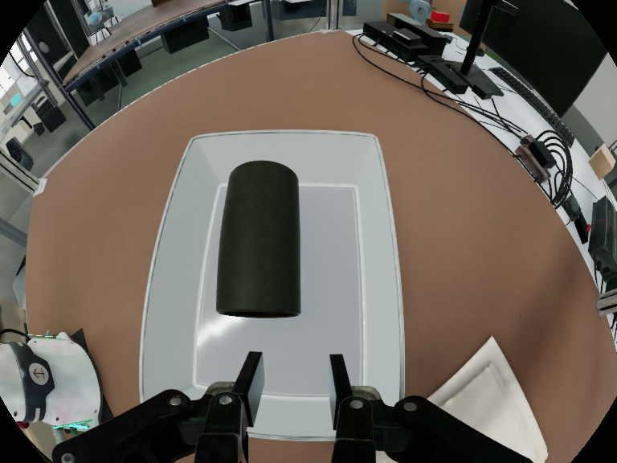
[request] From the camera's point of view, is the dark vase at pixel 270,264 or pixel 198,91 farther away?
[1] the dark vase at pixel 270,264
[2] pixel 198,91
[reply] [2]
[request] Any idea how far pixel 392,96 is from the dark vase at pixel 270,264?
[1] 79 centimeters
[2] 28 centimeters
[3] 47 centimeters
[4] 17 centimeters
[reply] [3]
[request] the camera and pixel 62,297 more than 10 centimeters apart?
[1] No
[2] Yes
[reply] [2]
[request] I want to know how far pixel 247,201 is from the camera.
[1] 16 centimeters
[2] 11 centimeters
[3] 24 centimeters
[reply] [3]
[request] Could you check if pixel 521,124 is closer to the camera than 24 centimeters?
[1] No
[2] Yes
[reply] [1]
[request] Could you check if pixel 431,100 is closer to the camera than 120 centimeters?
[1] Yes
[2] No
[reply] [1]
